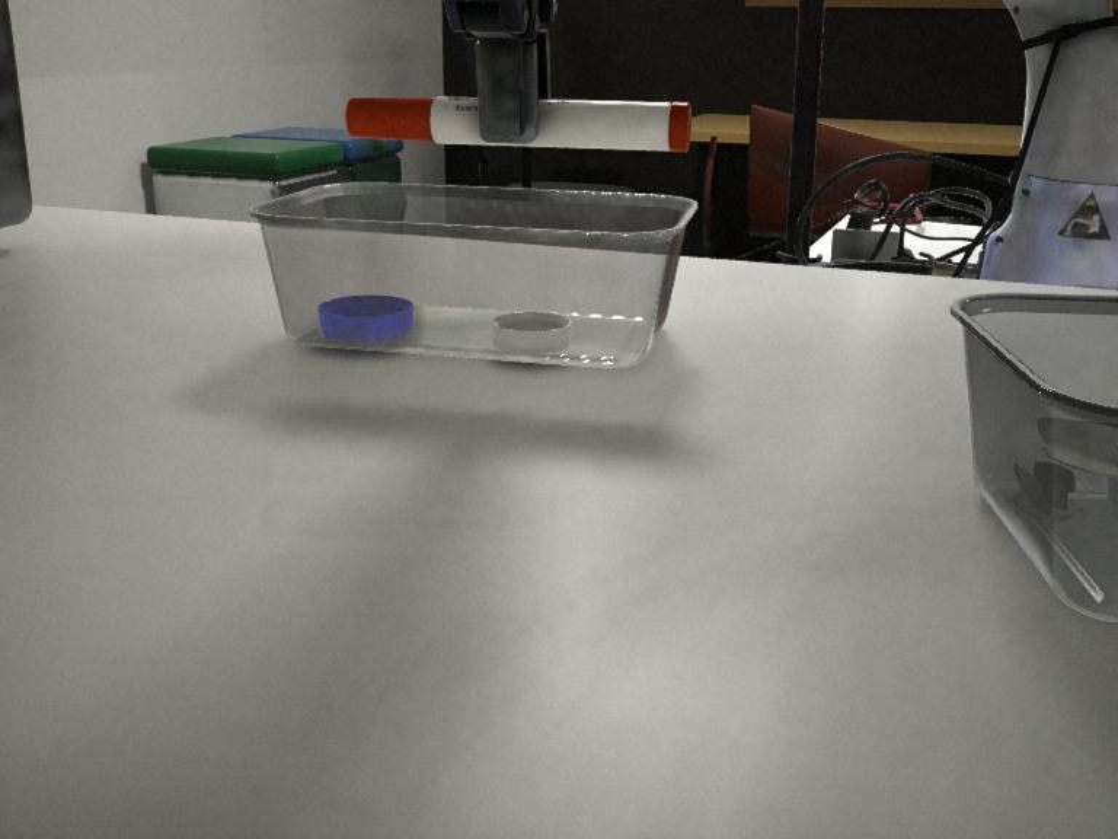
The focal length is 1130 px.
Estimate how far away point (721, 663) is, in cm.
23.4
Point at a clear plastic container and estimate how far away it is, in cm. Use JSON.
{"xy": [622, 258], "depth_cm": 40.7}
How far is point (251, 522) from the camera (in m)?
0.30
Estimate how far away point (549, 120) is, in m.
0.42
